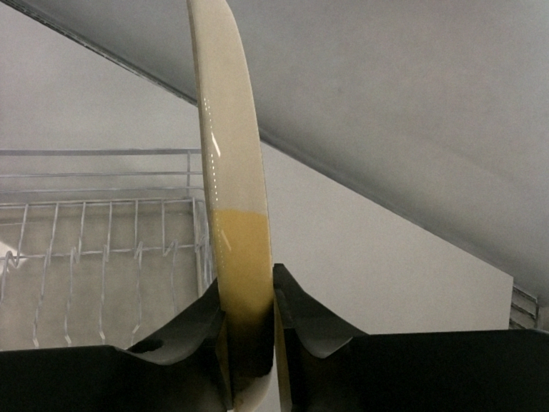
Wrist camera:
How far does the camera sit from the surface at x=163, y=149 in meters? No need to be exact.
0.36
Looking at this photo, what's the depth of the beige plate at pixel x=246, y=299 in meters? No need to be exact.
0.09
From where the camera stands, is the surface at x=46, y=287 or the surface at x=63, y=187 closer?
surface at x=46, y=287
